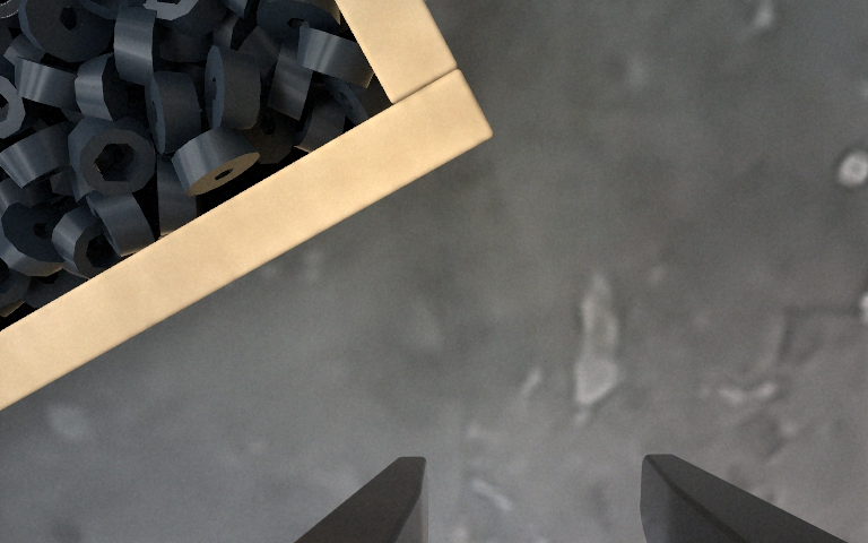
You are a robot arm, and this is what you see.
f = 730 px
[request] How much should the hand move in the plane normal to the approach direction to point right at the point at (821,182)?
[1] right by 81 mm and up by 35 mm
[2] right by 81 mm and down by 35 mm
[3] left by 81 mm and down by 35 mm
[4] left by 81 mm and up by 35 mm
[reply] 1
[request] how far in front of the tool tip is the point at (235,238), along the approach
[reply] 6 mm
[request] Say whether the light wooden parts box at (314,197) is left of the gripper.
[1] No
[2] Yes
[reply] 2
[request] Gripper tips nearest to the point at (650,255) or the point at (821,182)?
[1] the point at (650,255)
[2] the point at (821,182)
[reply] 1
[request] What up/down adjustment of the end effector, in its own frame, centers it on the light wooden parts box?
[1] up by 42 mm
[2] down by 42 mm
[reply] 1
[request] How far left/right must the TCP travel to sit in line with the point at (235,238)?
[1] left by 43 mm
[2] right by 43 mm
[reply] 1
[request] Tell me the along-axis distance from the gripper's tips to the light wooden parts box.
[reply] 6 mm
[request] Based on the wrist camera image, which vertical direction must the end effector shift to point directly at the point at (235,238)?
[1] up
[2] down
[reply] 1
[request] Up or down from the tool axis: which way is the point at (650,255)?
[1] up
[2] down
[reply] 1
